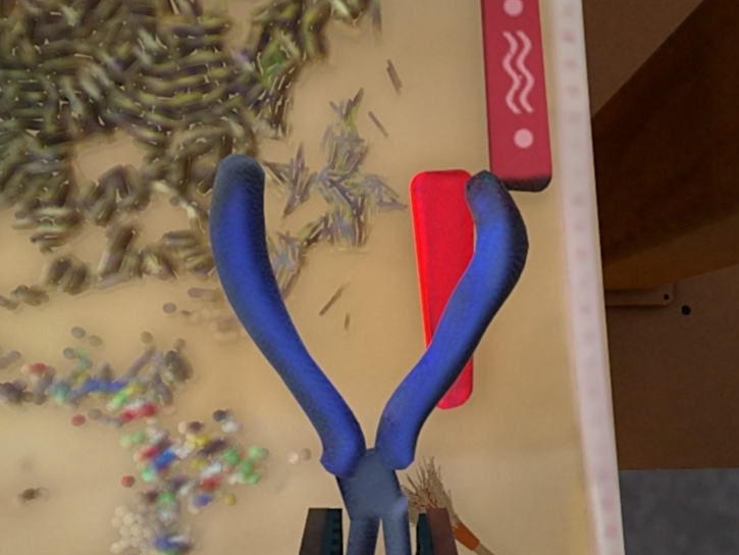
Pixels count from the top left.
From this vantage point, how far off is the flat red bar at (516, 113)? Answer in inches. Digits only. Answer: 8.0
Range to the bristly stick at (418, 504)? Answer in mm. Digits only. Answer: 179
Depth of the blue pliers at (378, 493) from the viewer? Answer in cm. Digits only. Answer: 14.0
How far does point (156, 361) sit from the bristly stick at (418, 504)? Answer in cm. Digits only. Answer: 10.3
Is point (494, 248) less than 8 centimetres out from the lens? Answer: No.
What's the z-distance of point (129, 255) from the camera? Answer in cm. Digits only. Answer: 19.8
